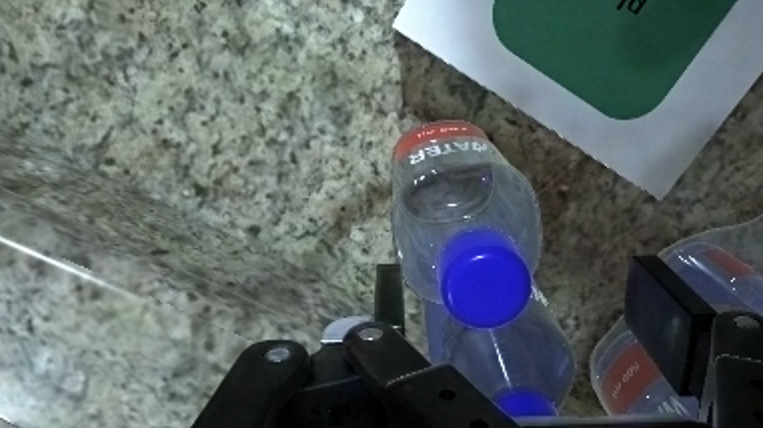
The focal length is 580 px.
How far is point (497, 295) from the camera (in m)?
0.191
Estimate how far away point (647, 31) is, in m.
0.271
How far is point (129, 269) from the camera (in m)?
0.264
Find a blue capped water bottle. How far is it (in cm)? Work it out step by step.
Pixel: (439, 199)
Edges: (392, 226), (528, 183)
Size in the image = sqrt((528 - 392)^2 + (226 - 183)^2) = 143 px
True size ≈ 5.7 cm
Distance = focal length * true size / size in the image = 580 * 5.7 / 143 = 23.1 cm
